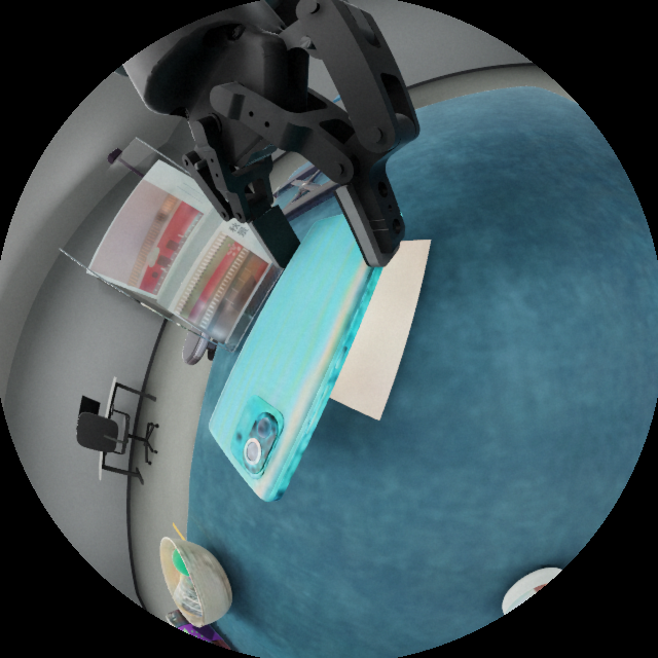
depth of the folding laptop stand @ [290, 212] relative to the light blue smartphone @ [270, 364], how much more
[A] 13 cm [B] 39 cm [C] 68 cm [D] 23 cm
-> [D]
ok so the spot at [403, 536] and the spot at [350, 457], which one is further away from the camera in this shot
[A] the spot at [350, 457] [B] the spot at [403, 536]
-> [A]
The cream bowl @ [196, 554] and the spot at [242, 434]: which of them is farther from the lens?
[A] the cream bowl @ [196, 554] [B] the spot at [242, 434]
-> [A]
Can you tell if the spot at [262, 534] is more than 6 cm away from the camera?
[A] No [B] Yes
-> [B]
Estimate the distance that separates the folding laptop stand @ [290, 212] and the light blue smartphone @ [270, 364].
[A] 48 cm [B] 31 cm [C] 75 cm [D] 118 cm
-> [B]
Tell me the distance from the camera to the spot at [442, 385].
[A] 59 cm [B] 27 cm [C] 129 cm [D] 12 cm
-> [D]
Can you tell how far the spot at [416, 500] is from the camera?
[A] 6 cm [B] 10 cm
-> [B]
